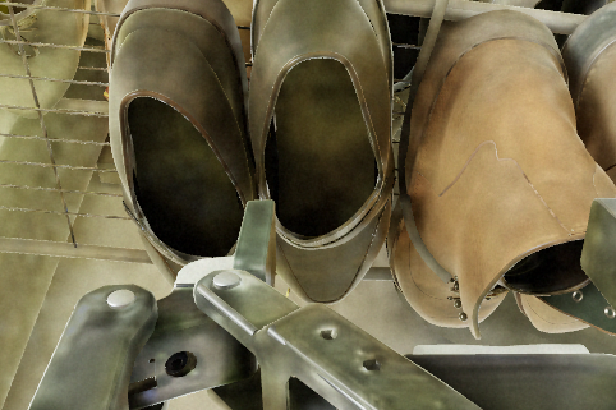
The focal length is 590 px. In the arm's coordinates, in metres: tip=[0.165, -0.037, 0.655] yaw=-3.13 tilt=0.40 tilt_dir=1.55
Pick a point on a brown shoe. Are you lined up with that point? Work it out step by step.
Brown shoe: at (478, 87)
Where the gripper would land: above the picture
Error right in the picture ≈ 0.057 m
Error up in the picture ≈ -0.070 m
Picture right, in the arm's axes = (cos(yaw), sin(yaw)) = (cos(-3.13), sin(-3.13)) = (-1.000, -0.012)
Picture up, in the arm's axes = (-sin(yaw), cos(yaw)) = (0.012, -1.000)
Move = error right × picture right + error up × picture up = 0.057 × (-1.000, -0.012) + (-0.070) × (0.012, -1.000) = (-0.058, 0.069) m
New position = tip + move = (0.165, -0.037) + (-0.058, 0.069) = (0.107, 0.032) m
Length of the move = √((-0.058)² + 0.069²) = 0.090 m
Lined up (within 0.02 m)? 0.090 ≥ 0.02, so no
